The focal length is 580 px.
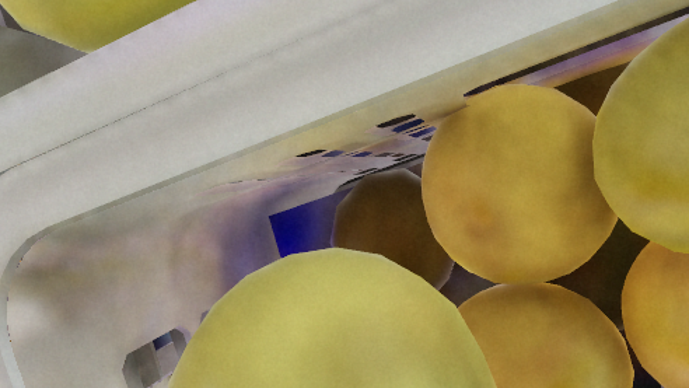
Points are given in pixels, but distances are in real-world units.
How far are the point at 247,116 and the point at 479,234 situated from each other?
0.275 feet

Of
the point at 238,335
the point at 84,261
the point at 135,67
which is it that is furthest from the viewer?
the point at 84,261

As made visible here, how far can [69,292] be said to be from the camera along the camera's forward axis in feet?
0.463

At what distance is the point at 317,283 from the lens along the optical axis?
0.269 feet

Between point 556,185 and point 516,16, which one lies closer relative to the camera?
point 516,16

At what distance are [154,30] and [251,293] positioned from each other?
5.4cm

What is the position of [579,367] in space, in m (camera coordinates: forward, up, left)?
(0.159, -0.048, -0.065)

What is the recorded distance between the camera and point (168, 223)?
17.6 cm

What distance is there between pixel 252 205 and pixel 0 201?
129 mm

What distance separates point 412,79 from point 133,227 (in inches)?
3.78

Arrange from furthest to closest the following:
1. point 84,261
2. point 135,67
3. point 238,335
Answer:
point 84,261, point 135,67, point 238,335

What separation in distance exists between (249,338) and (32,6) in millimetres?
91

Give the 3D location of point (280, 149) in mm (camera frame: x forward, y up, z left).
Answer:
(115, 9, 13)

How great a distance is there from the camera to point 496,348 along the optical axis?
16.6cm

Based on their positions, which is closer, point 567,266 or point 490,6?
point 490,6

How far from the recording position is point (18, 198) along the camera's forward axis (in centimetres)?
11.5

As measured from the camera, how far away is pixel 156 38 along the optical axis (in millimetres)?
106

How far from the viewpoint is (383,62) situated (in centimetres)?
9.6

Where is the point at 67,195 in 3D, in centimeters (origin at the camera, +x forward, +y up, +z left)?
(11.2, 0.0, 5.5)

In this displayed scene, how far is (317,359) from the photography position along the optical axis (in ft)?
0.240

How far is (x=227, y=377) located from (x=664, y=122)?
94mm

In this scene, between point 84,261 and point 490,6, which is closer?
point 490,6

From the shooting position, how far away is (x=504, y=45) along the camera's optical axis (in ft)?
0.304
